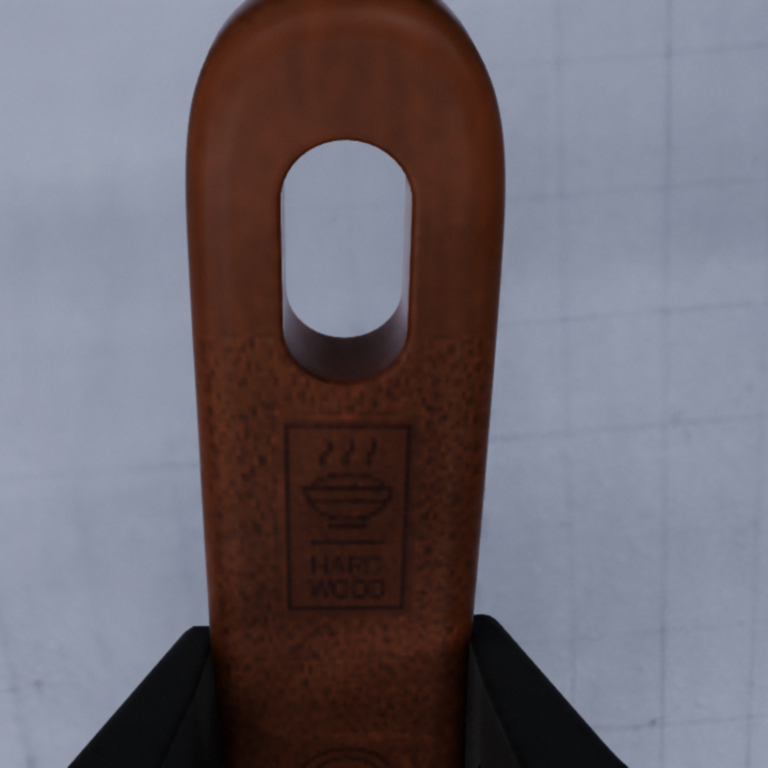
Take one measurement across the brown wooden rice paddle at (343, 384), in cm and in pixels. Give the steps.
True size ≈ 2.5 cm
Edge pixels: (195, 384), (492, 384)
Size in the image = 492 - 195 = 297 px
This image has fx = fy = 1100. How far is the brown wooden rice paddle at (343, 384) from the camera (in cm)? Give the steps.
Distance = focal length × true size / size in the image = 1100 × 2.5 / 297 = 9.3 cm
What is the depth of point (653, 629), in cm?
23.3
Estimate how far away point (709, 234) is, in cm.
20.5
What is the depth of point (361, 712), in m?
0.107
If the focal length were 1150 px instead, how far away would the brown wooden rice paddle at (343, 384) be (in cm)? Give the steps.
Distance = focal length × true size / size in the image = 1150 × 2.5 / 297 = 9.7 cm
